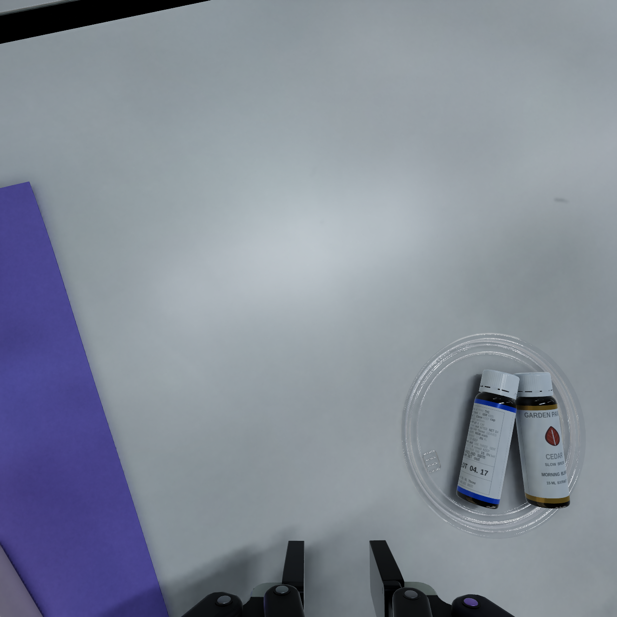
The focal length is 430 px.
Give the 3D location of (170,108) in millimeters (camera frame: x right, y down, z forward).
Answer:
(-86, -125, 270)

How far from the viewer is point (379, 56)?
29.8 cm

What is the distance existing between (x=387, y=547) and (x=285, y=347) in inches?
4.78

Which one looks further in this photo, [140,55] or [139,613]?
[140,55]

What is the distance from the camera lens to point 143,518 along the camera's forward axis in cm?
23.8

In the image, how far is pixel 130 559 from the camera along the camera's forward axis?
0.232 m

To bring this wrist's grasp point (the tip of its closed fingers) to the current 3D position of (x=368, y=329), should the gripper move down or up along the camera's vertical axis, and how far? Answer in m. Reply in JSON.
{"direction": "up", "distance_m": 0.099}

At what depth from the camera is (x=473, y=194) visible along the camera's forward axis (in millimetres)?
295

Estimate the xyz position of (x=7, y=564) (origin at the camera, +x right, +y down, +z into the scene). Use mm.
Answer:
(-153, 130, 219)

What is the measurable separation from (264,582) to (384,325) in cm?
16.4

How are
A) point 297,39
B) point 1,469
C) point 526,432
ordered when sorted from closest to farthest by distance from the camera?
point 1,469 → point 526,432 → point 297,39

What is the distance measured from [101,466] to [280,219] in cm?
17.5

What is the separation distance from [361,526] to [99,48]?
13.08 inches

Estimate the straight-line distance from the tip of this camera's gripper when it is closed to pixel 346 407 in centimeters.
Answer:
9.3

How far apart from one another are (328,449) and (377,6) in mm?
301

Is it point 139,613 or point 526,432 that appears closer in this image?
point 139,613

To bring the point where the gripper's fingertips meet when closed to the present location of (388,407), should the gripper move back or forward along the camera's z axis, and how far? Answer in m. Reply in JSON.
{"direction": "forward", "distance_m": 0.080}

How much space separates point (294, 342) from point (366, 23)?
22.6 cm

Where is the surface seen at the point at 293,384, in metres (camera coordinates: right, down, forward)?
(-0.009, 0.046, 0.260)

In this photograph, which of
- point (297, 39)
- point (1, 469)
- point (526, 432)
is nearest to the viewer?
point (1, 469)

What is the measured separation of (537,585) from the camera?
26.7 centimetres

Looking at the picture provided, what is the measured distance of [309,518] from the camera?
0.252 meters

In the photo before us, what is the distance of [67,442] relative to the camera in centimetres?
23.5

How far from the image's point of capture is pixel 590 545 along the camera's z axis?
0.904 feet

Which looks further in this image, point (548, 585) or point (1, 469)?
point (548, 585)

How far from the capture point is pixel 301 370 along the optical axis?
0.859 ft

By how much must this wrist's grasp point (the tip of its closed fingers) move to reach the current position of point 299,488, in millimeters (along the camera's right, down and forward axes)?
(-18, -7, 66)
